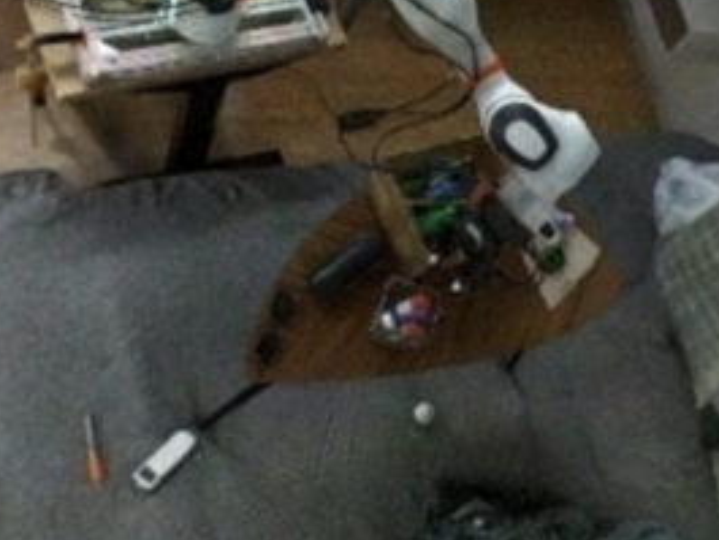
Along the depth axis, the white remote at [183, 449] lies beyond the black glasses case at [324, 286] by 0.33 m.
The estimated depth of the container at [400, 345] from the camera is 1.73 m.
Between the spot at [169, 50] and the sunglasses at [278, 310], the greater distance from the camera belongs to the spot at [169, 50].
